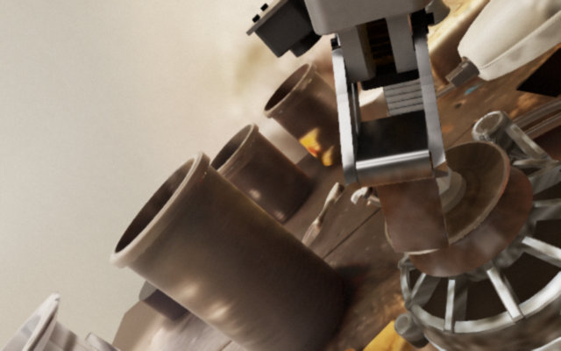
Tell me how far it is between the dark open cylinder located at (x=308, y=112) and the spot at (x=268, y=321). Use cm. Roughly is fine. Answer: Roughly 32cm
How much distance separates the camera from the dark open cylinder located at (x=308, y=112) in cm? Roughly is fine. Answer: Roughly 62cm
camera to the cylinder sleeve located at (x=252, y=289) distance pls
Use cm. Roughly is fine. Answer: Roughly 38cm
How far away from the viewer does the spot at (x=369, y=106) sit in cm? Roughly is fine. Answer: Roughly 58cm
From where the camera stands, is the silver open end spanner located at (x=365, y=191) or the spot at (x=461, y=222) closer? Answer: The spot at (x=461, y=222)
